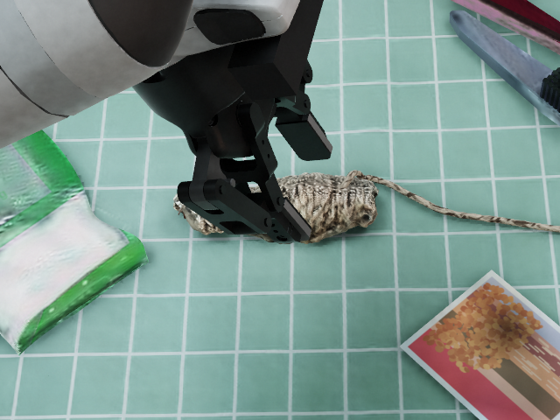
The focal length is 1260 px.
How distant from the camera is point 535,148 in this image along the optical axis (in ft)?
3.232

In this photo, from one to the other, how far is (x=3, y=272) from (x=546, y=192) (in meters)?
0.413

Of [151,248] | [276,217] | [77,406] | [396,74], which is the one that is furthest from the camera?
[396,74]

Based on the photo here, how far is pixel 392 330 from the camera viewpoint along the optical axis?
0.914 metres

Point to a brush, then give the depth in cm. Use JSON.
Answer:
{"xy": [517, 68], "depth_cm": 101.2}

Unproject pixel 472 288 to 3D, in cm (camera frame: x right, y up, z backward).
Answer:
(14.0, -5.7, -92.4)

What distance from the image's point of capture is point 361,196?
93.2cm

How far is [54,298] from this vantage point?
35.79 inches

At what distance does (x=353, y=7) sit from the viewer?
3.503 feet

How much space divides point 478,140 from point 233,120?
0.365 meters

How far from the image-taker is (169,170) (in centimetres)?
99.6

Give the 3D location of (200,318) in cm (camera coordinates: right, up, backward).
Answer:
(-5.8, -7.9, -92.9)

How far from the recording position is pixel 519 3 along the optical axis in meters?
1.028

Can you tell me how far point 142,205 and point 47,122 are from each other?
46.4 cm

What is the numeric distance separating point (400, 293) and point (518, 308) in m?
0.086

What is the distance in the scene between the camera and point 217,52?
628 millimetres

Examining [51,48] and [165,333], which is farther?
[165,333]

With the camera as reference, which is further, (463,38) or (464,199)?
(463,38)
